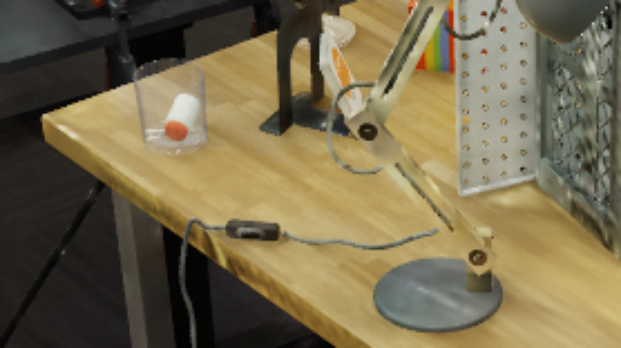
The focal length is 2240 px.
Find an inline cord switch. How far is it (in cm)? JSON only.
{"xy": [262, 230], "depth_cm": 268.5}
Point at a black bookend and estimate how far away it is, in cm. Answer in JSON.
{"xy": [291, 114], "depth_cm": 291.6}
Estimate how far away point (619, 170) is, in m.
2.587
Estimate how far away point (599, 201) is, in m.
2.680
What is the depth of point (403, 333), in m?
2.539
